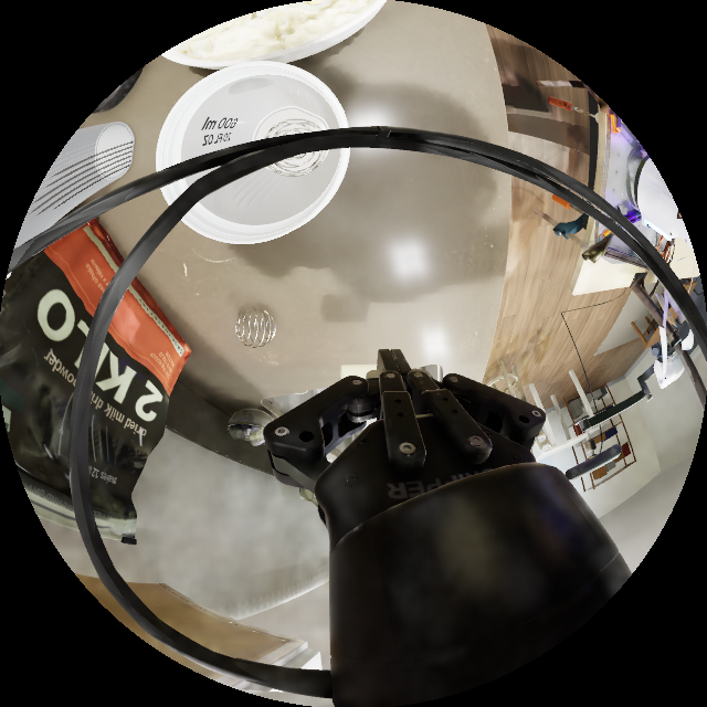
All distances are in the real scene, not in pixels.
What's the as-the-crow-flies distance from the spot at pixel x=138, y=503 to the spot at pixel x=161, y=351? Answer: 11.6 inches
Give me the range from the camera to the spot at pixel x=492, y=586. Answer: 0.8 inches
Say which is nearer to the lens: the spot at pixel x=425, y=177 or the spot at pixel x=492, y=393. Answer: the spot at pixel x=492, y=393
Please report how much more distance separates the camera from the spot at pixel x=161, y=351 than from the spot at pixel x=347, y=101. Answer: 5.5 inches
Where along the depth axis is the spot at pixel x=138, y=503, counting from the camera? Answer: 10.1 inches
